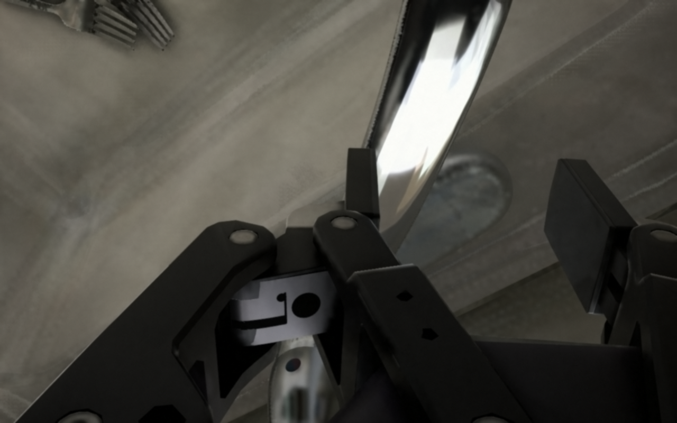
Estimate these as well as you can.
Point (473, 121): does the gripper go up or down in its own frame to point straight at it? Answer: down
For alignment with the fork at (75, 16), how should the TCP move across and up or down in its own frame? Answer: left: 10 in / down: 1 in
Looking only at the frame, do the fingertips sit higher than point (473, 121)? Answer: no
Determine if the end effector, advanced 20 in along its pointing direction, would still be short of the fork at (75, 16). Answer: no
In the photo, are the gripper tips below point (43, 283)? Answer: no
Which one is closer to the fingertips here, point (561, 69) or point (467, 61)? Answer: point (467, 61)
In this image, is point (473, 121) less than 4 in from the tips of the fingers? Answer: no
